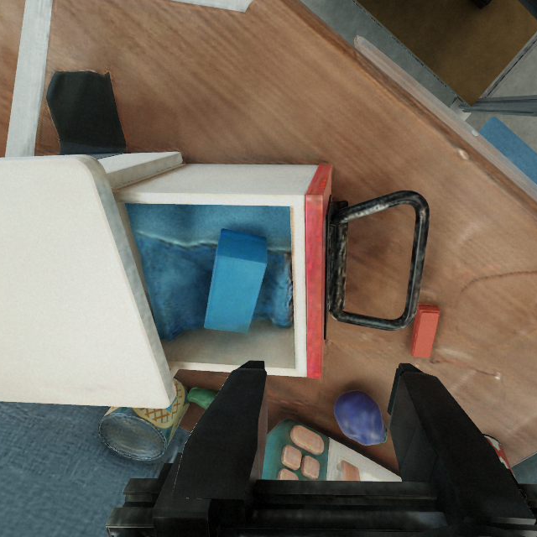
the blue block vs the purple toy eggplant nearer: blue block
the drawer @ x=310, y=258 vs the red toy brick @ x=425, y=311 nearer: drawer
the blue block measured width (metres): 0.028
